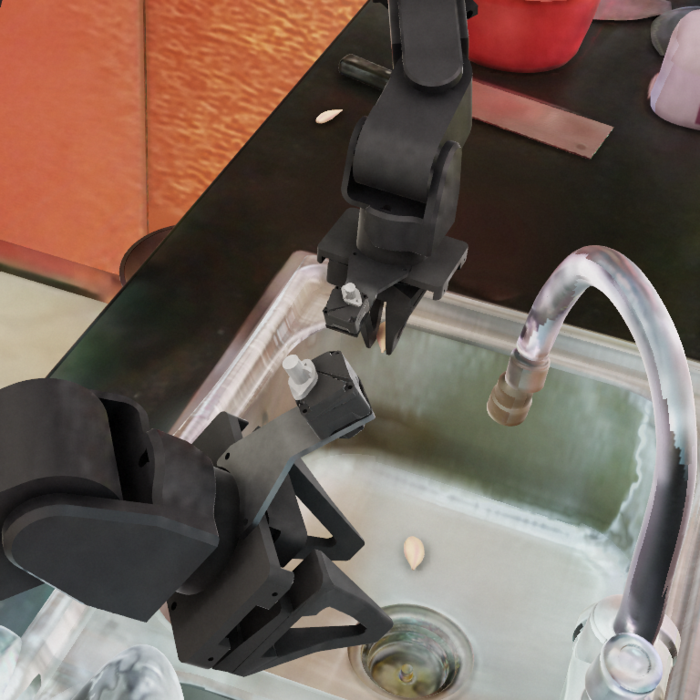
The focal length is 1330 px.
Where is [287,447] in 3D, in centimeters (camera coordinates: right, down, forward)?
(-2.6, 4.1, 56.2)

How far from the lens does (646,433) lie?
1.15 metres

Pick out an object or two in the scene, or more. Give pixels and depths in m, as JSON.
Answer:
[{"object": "silver tap knob", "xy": [636, 676], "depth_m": 0.714}, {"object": "chrome tap spout", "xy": [652, 323], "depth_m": 0.711}, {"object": "cleaver", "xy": [583, 136], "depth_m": 1.416}, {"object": "garlic clove", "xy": [415, 559], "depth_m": 1.198}]

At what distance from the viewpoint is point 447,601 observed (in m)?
1.18

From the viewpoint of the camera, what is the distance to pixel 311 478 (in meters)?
0.63

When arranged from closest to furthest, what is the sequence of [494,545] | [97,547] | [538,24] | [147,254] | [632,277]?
[97,547] < [632,277] < [494,545] < [538,24] < [147,254]

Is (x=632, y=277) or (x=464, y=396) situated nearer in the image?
(x=632, y=277)

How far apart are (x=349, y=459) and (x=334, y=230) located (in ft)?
1.03

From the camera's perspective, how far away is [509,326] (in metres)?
1.17

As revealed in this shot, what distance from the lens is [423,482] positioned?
1.26 metres

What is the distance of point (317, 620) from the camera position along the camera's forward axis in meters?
1.15

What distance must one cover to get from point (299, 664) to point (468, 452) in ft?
0.85

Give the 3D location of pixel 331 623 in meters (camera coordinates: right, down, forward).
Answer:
(-0.016, 0.236, 1.149)

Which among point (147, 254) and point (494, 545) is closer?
point (494, 545)

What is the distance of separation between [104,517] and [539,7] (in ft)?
3.48

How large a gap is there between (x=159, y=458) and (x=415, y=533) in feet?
2.33

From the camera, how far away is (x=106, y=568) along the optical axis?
534 millimetres

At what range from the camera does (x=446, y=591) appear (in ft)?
3.91
